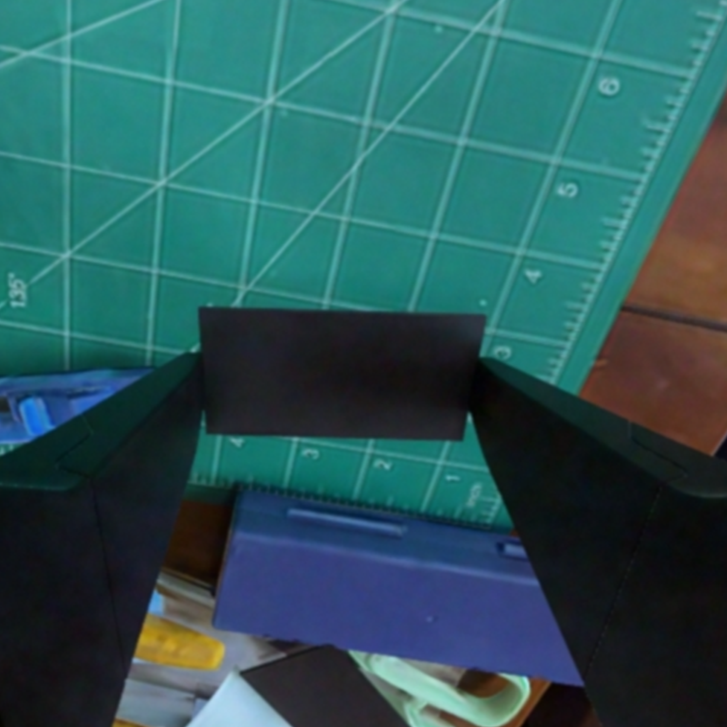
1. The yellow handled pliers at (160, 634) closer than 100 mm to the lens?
No
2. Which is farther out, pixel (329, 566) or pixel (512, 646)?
Pixel (512, 646)
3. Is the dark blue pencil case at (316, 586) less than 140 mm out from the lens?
No
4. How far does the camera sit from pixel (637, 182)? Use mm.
143 mm
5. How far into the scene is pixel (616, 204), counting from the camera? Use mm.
145 mm
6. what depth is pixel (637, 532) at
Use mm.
71 mm
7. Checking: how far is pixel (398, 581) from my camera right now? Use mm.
181 mm
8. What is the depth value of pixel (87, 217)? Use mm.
130 mm
